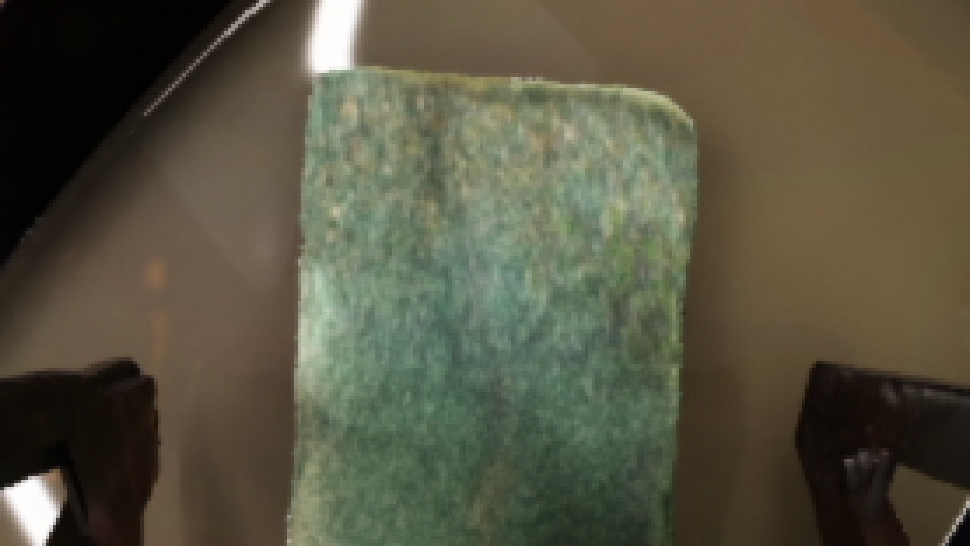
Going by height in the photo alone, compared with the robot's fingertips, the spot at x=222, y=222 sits higher.
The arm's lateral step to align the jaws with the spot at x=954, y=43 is 10.4cm to the right.
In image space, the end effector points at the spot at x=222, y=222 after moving up.
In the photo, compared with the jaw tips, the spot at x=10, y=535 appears lower.
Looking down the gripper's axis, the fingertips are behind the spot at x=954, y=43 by 4.9cm.
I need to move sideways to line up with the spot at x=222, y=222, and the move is 4.3cm to the left.
